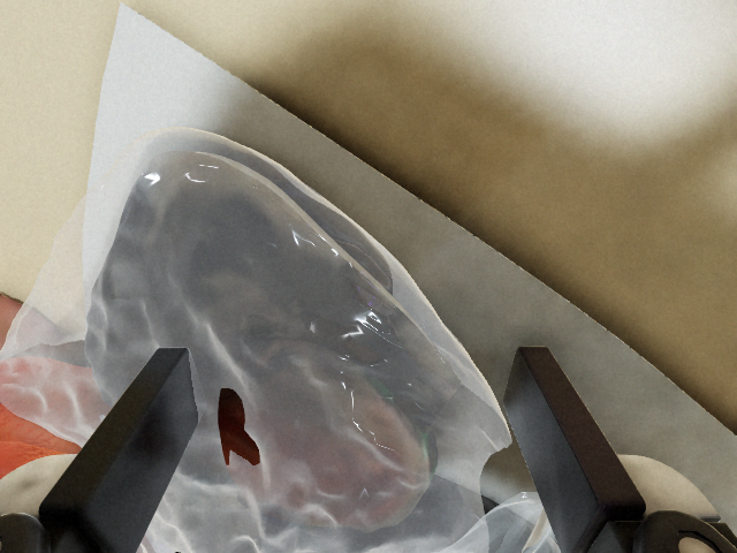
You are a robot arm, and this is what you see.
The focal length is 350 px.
### Would you say the spot at pixel (507, 323) sits under 12 cm away from the camera? Yes or no?
Yes.

### Judging by depth only, is the spot at pixel (90, 165) nearer to the viewer than the spot at pixel (576, 108)? Yes or no?
No.

### From the camera, how far is the spot at pixel (567, 461), in cm?
6.3

### Which is nearer in depth, the spot at pixel (115, 502) or the spot at pixel (422, 280)?
spot at pixel (115, 502)

### How far is the spot at pixel (442, 241) away from the spot at pixel (567, 461), in cm?
5.2

